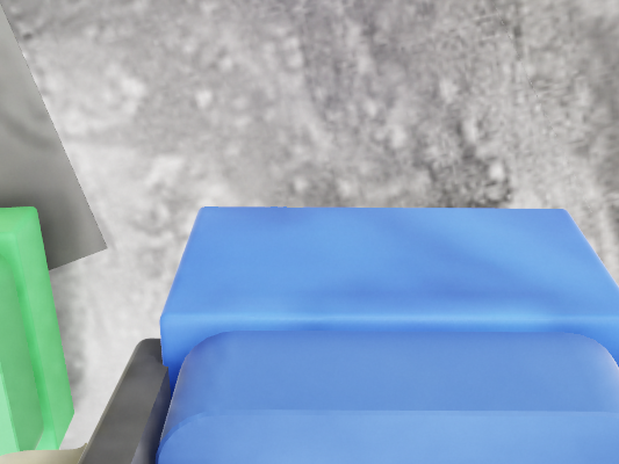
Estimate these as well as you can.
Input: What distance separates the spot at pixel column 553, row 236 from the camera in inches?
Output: It's about 5 inches away.
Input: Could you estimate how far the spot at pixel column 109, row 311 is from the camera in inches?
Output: Looks like 9 inches.
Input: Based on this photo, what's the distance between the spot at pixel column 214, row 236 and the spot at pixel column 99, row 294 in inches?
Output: Looks like 4 inches.
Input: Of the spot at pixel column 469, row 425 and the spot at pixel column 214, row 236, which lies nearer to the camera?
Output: the spot at pixel column 469, row 425
